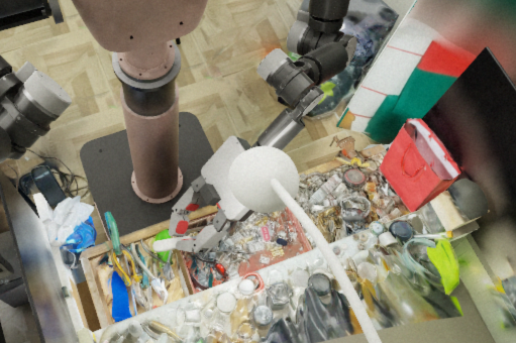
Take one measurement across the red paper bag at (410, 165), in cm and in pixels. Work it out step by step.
True span ≈ 16.3 cm
Edges: (388, 183), (441, 143)
Span in the image = √((441 − 388)² + (183 − 143)²) = 66 px
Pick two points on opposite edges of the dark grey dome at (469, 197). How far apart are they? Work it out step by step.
True span ≈ 8.6 cm
Edges: (457, 181), (483, 215)
Span in the image = √((483 − 457)² + (215 − 181)²) = 43 px
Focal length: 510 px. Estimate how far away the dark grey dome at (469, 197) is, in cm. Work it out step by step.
Depth = focal length × true span / span in the image = 510 × 8.6 / 43 = 102.0 cm
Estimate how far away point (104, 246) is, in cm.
120.5
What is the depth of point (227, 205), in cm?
100.9
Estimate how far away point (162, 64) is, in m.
1.175
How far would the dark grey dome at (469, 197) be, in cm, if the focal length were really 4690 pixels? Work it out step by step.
Depth = focal length × true span / span in the image = 4690 × 8.6 / 43 = 938.0 cm
